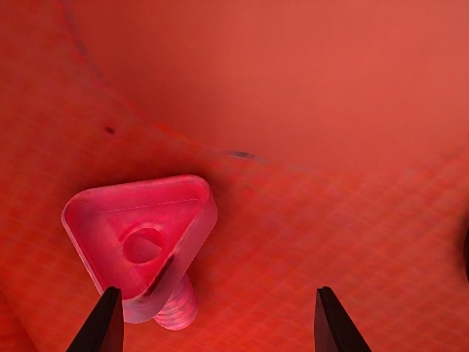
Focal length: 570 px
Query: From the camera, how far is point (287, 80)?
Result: 6.4 inches
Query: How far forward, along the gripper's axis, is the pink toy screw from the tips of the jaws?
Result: 2.5 inches
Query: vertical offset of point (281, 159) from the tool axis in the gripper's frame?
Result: 0.5 inches up
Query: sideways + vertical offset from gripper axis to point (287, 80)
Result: 0.8 inches right, 1.5 inches up
